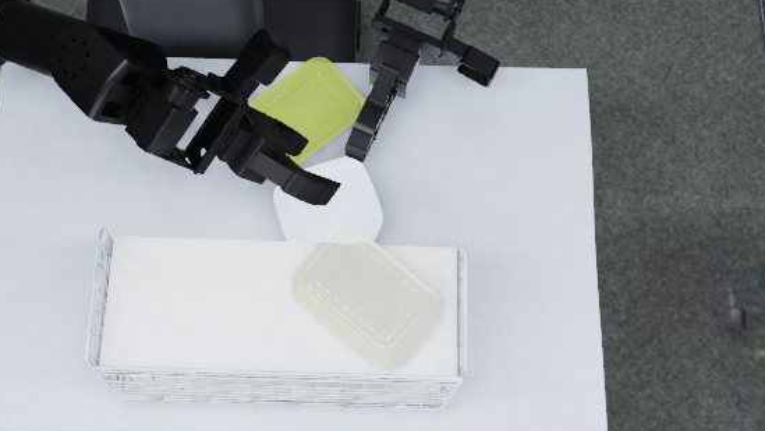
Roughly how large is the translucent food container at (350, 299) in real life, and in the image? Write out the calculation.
Actual span ~ 16.2 cm
Opposite edges: (309, 250), (422, 344)
Apparent span = sqrt((422 - 309)**2 + (344 - 250)**2) = 147 px
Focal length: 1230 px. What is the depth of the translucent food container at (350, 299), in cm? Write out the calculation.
Depth = focal length * actual span / apparent span = 1230 * 16.2 / 147 = 135.6 cm
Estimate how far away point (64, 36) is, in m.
1.330
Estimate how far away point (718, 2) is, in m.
2.502
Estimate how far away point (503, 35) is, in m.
2.437
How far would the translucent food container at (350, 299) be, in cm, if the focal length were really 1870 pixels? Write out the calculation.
Depth = focal length * actual span / apparent span = 1870 * 16.2 / 147 = 206.1 cm
